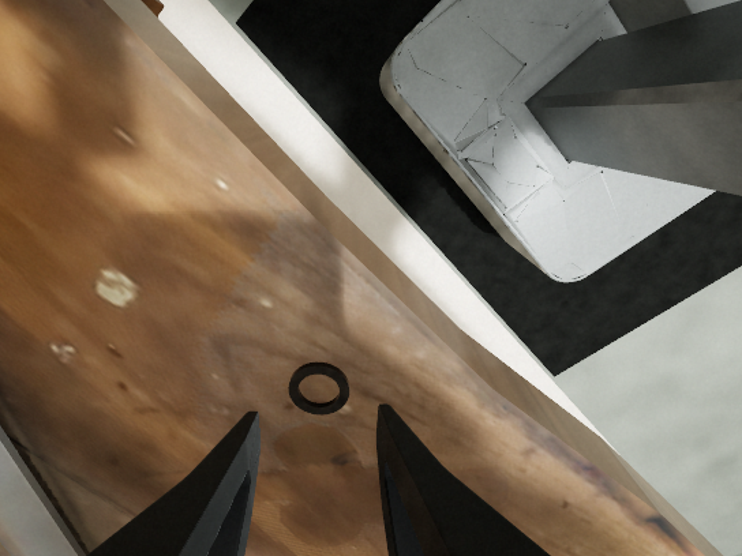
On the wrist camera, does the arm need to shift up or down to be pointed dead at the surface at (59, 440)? down
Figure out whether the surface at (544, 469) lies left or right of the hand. right
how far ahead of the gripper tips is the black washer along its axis approx. 1.3 cm
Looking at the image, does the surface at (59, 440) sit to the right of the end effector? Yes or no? no
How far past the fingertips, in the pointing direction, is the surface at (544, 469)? approx. 1.1 cm
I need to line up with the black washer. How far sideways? left by 0.7 cm
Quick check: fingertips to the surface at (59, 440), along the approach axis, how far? approx. 2.0 cm
